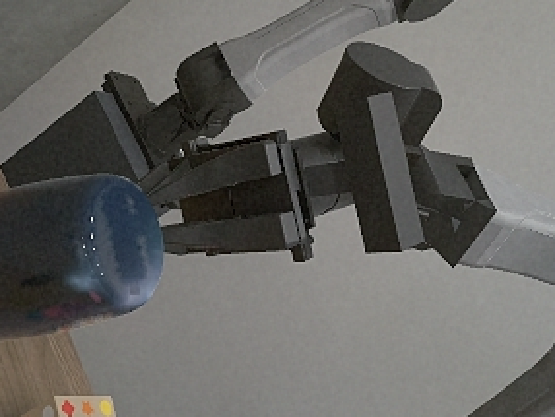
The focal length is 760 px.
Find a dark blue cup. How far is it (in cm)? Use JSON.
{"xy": [18, 235], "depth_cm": 37.9}
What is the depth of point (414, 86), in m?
0.491
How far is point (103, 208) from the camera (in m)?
0.378
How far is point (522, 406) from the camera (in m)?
0.681
